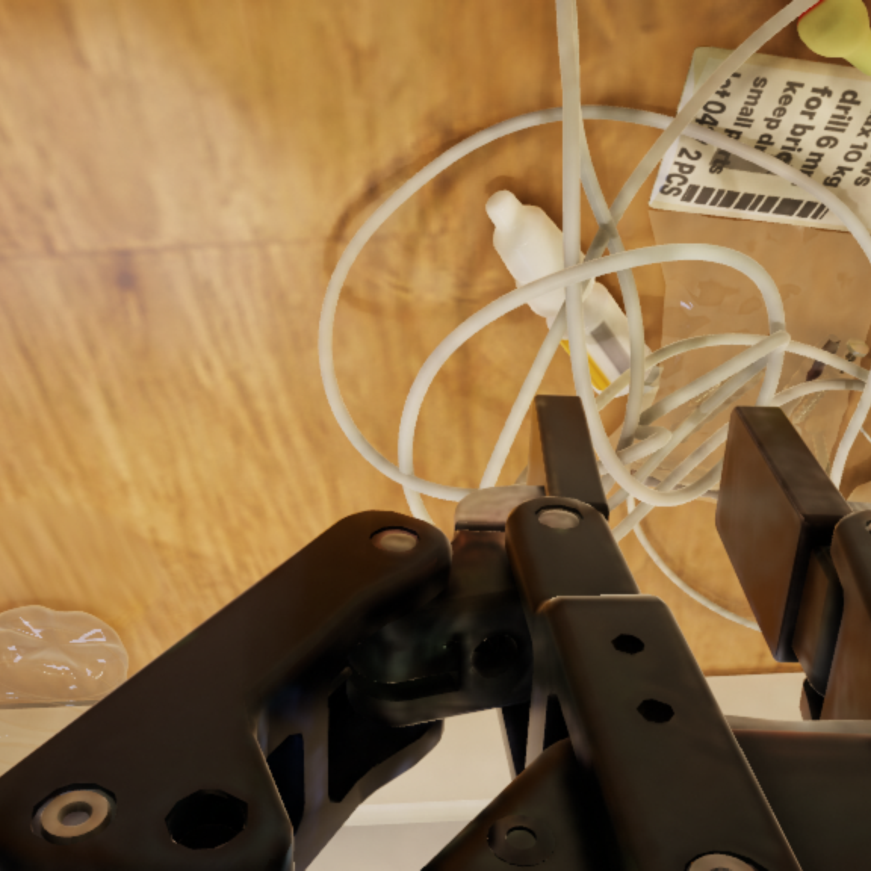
gripper lateral delta to the point at <454, 409>	30 millimeters to the left
the point at <454, 409> depth along approach from fingertips	182 millimeters
the point at <528, 64> offset from the gripper tips along pointing direction	133 millimeters
the point at <230, 236> side-to-side offset from the fingertips	94 millimeters to the left
wrist-cam gripper alignment to the point at <528, 64>	13 millimeters to the left / 44 millimeters up
